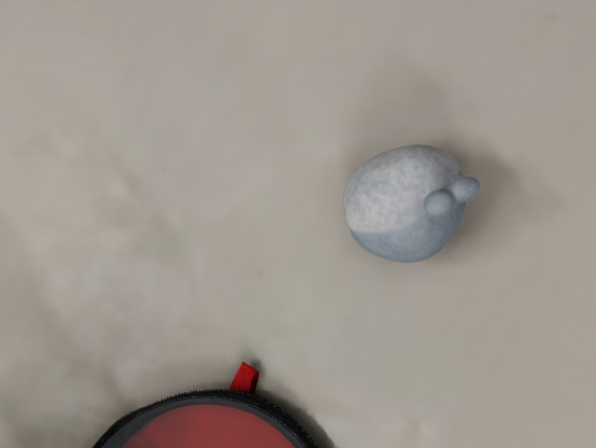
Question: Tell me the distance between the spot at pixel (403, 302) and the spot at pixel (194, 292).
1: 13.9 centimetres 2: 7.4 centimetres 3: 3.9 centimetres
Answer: 1

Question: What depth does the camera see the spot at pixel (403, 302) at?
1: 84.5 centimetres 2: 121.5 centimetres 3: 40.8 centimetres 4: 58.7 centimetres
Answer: 4

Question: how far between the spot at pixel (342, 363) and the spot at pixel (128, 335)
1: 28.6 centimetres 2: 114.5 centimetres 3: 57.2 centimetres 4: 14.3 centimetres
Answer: 4

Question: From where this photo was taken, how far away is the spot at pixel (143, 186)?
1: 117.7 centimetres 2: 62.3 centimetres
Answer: 2

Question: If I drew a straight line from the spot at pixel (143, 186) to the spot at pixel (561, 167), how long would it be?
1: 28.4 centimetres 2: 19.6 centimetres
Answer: 1

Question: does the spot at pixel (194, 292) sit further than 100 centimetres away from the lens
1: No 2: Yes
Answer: 1

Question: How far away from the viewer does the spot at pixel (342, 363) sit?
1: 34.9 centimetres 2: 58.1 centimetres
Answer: 2

